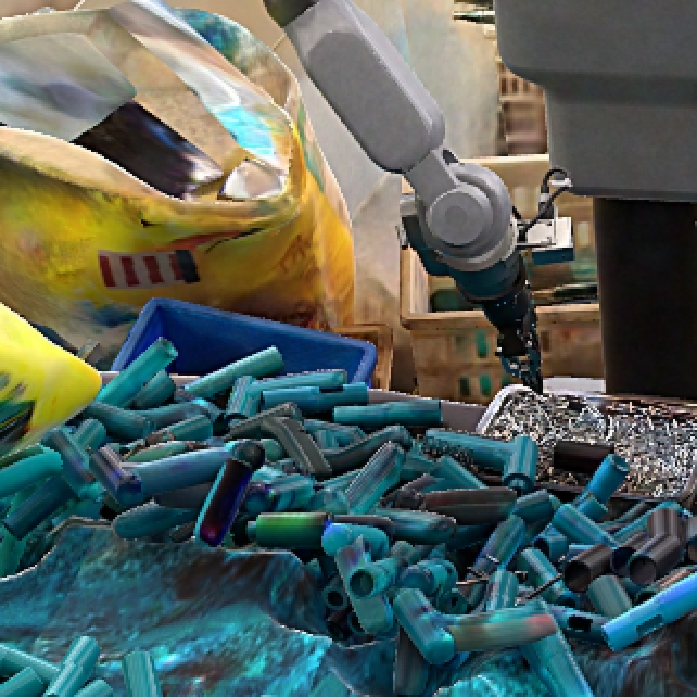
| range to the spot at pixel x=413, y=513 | 332 centimeters |
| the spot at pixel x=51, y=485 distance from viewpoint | 335 centimeters |
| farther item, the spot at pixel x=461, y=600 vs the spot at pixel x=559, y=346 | the spot at pixel x=559, y=346 |
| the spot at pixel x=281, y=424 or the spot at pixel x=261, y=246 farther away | the spot at pixel x=261, y=246 |
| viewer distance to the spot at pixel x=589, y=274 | 463 centimeters |
